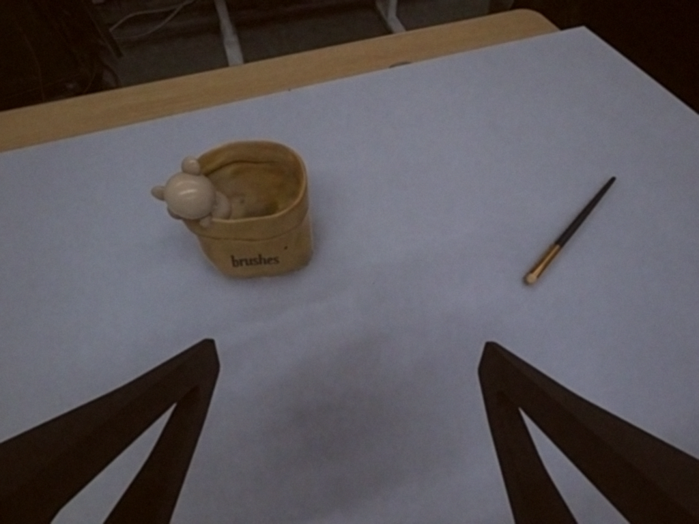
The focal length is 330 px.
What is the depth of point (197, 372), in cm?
9.9
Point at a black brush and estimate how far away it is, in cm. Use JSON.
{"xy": [530, 278], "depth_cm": 25.5}
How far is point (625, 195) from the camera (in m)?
0.302
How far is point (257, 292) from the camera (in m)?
0.253
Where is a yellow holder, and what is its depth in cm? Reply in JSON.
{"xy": [250, 190], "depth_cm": 26.1}
